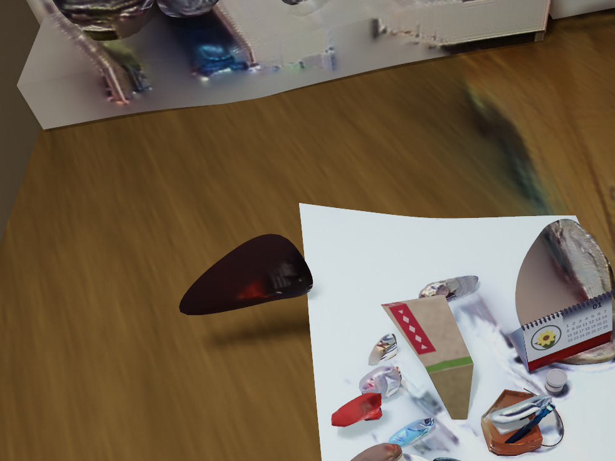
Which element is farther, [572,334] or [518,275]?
[518,275]

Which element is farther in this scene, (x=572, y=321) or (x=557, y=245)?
(x=557, y=245)

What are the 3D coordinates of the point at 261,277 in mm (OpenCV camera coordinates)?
(-137, 138, 1879)

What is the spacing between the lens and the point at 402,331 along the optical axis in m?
1.70

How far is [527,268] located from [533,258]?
39 mm

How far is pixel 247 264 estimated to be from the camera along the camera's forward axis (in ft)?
6.05

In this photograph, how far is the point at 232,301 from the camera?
1.97 meters

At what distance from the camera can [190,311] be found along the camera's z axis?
2.03 m

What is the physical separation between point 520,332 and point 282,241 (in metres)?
0.68

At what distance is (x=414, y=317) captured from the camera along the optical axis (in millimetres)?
1702

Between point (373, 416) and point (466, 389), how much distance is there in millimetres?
257

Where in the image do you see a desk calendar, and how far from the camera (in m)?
[575,329], 1.682 m

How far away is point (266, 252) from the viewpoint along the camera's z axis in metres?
1.79

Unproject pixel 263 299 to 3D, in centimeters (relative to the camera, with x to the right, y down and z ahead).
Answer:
(-13.6, 21.4, 197.4)

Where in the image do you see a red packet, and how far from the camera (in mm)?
(367,412), 1621 mm

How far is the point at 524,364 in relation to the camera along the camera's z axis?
174.4 centimetres

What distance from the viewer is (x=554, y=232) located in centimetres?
198.2

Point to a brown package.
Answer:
[448, 367]

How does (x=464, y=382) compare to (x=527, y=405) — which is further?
(x=464, y=382)

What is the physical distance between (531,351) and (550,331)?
74mm
